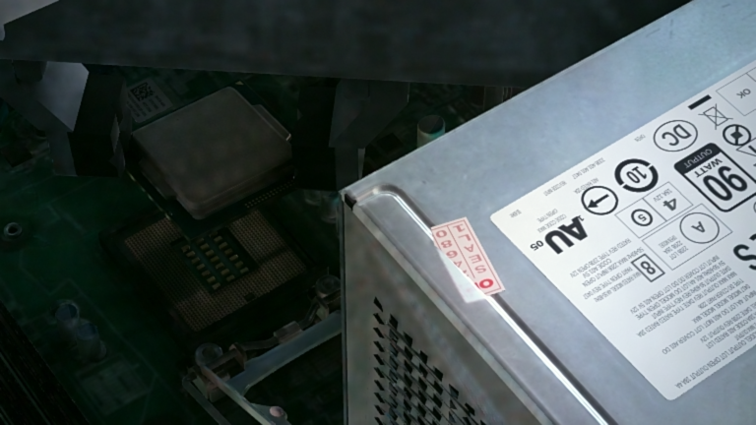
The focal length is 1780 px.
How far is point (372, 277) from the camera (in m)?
0.29
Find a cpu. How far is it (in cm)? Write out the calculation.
Pixel: (214, 149)
Edges: (146, 194), (286, 123)
Apparent size = √((286 - 146)² + (194 - 123)²) = 157 px
Physical size ≈ 3.8 cm
Depth = focal length × physical size / apparent size = 1780 × 3.8 / 157 = 43.1 cm
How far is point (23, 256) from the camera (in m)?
0.46
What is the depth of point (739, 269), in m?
0.28
